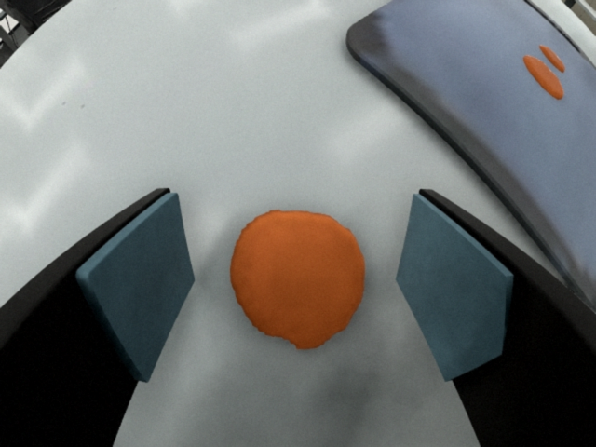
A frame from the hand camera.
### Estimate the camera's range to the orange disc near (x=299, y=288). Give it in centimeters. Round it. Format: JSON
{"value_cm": 8}

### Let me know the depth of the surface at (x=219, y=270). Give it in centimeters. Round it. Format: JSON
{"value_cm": 8}

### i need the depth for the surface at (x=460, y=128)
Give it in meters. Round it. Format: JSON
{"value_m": 0.09}

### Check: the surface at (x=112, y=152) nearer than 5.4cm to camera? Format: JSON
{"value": false}

